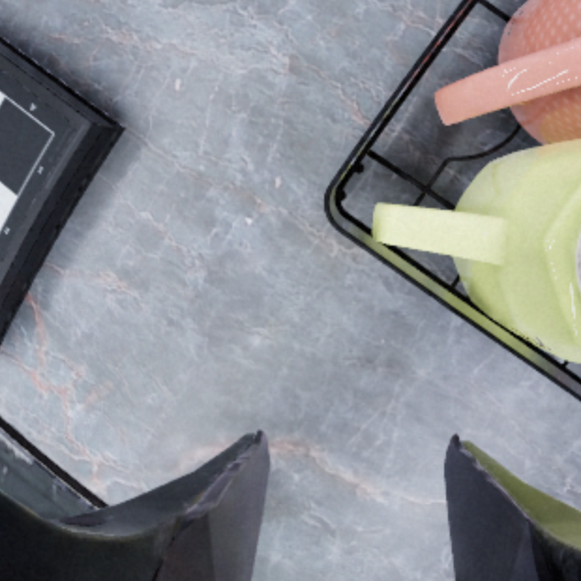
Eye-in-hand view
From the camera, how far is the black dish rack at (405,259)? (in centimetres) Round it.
about 26 cm

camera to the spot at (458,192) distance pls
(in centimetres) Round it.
about 28 cm

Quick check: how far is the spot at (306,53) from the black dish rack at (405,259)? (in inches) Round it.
about 4 in

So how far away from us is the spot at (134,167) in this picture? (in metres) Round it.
about 0.29 m

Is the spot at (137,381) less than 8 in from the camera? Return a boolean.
false

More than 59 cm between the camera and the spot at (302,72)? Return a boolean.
false

